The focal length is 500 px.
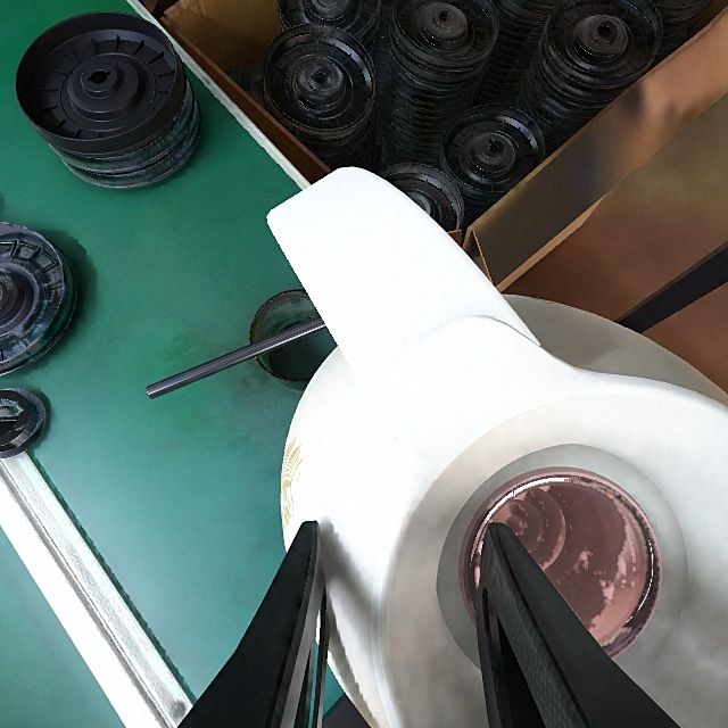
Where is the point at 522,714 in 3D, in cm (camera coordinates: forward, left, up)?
(8.7, -2.8, -6.2)

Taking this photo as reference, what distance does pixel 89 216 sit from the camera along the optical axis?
1.512ft

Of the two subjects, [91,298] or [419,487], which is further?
[91,298]

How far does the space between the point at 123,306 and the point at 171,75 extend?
0.695 ft

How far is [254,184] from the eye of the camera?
47.1cm

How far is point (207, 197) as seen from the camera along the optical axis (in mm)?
467

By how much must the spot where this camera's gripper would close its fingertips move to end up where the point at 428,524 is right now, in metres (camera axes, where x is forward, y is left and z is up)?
(-0.015, -0.004, 0.009)

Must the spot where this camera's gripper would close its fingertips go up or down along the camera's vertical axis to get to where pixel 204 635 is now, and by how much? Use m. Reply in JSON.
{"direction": "down", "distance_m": 0.163}

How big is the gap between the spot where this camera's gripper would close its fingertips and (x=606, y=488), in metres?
0.046

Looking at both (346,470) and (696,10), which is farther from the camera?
(696,10)

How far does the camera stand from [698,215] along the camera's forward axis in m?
1.295

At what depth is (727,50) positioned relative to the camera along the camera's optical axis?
631mm

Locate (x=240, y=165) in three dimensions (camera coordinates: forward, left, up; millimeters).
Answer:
(477, 119, 191)

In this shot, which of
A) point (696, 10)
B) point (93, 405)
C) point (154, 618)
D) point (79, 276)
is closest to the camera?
point (154, 618)

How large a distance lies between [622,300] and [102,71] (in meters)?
1.185

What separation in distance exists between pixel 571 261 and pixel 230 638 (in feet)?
3.882

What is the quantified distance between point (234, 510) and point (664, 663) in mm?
335

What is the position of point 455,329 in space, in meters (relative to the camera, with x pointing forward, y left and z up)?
(0.084, -0.016, 0.006)

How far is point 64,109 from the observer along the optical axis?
1.416ft

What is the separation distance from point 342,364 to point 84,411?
350mm

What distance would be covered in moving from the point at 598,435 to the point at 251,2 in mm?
791

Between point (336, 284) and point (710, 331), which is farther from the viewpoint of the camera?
point (710, 331)

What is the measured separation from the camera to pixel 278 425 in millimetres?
410

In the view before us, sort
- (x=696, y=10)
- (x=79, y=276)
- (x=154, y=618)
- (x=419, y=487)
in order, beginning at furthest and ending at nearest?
1. (x=696, y=10)
2. (x=79, y=276)
3. (x=154, y=618)
4. (x=419, y=487)

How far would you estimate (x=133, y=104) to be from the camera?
42.9 centimetres

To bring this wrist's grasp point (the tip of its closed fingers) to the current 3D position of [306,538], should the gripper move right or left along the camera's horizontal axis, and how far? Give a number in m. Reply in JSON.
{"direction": "left", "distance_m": 0.019}

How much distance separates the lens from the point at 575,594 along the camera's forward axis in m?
0.128
